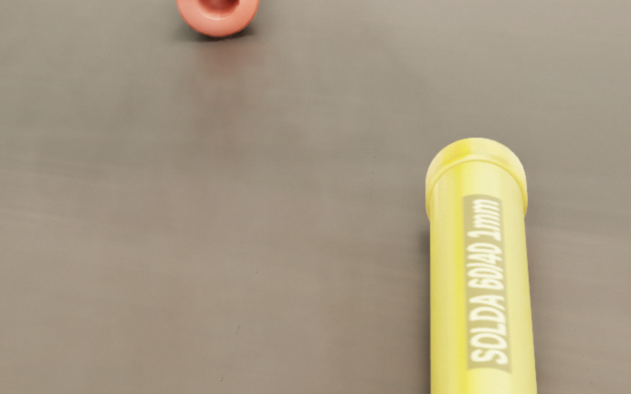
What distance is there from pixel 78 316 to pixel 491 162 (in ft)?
0.227

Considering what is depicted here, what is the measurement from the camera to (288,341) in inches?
17.65

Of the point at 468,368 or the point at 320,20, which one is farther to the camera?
the point at 320,20

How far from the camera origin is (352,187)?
50.2 centimetres

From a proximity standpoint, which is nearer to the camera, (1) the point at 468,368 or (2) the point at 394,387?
(1) the point at 468,368

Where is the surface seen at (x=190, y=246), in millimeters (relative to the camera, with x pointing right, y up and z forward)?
(-21, -8, 486)

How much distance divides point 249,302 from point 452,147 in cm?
4.1

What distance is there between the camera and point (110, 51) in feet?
1.897

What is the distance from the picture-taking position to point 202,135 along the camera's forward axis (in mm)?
531

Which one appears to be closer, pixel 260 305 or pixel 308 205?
pixel 260 305

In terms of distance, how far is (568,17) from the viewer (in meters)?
0.568

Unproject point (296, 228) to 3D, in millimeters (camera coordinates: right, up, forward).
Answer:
(-3, -5, 488)

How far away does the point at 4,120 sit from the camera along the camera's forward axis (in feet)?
1.801

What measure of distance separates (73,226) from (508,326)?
0.110 meters

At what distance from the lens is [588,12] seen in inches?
22.43

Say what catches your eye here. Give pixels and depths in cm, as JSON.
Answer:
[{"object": "yellow solder tube", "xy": [480, 390], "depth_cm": 39.3}]

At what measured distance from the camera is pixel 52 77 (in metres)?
0.568

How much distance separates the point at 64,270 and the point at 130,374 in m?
0.043
